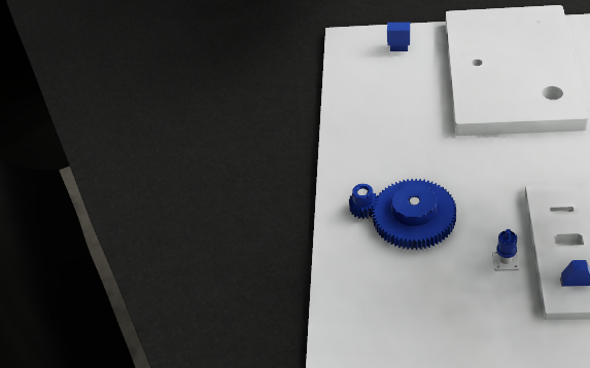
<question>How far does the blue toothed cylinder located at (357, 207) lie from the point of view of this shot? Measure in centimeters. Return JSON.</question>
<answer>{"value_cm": 67.1}</answer>
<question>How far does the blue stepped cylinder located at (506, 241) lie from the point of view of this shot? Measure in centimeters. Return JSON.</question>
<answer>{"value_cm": 61.7}</answer>
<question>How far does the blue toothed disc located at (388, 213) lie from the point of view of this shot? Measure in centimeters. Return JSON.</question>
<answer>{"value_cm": 66.5}</answer>
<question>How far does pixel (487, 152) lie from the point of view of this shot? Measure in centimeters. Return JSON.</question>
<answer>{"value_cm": 71.0}</answer>
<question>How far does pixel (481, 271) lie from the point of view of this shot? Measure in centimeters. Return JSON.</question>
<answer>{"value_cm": 63.2}</answer>
